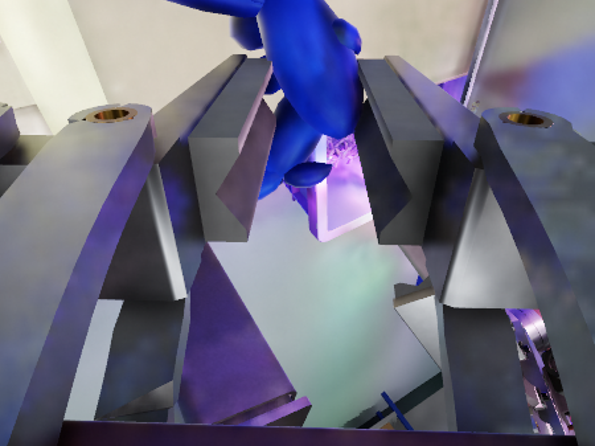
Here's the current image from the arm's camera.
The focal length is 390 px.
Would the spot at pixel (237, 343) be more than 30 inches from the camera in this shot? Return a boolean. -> false
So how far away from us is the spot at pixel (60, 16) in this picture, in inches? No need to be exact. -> The distance from the camera to the spot at pixel (60, 16) comes out to 6 inches.
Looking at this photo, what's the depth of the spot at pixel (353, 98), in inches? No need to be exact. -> The picture puts the spot at pixel (353, 98) at a depth of 4 inches.
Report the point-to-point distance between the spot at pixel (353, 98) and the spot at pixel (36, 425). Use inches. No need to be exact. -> The direct distance between the spot at pixel (353, 98) and the spot at pixel (36, 425) works out to 4 inches.
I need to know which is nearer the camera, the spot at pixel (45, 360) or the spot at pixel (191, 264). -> Looking at the spot at pixel (45, 360) and the spot at pixel (191, 264), what sits nearer the lens is the spot at pixel (45, 360).
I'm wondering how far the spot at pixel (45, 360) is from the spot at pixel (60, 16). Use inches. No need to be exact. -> The straight-line distance between the spot at pixel (60, 16) and the spot at pixel (45, 360) is 7 inches.
